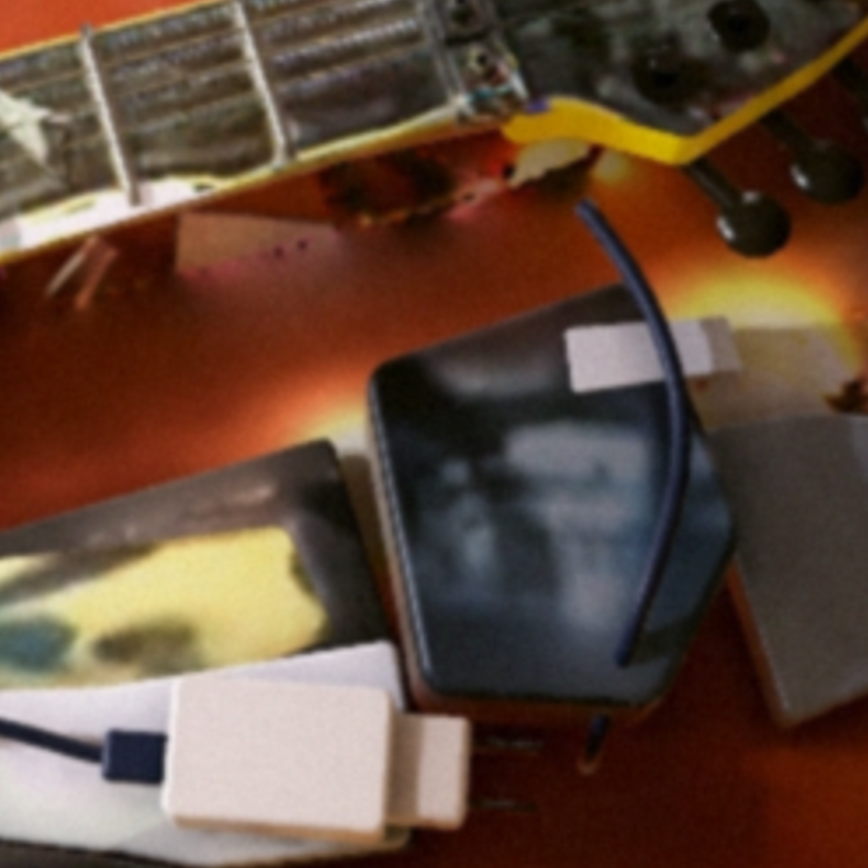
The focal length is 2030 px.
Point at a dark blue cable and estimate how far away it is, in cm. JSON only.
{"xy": [120, 747], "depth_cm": 42.1}
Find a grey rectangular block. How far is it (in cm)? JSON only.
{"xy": [817, 547], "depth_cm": 44.1}
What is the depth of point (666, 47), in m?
0.43
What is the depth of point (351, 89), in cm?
42.0
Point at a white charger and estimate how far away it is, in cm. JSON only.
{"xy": [362, 754], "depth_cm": 41.0}
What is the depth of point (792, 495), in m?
0.44
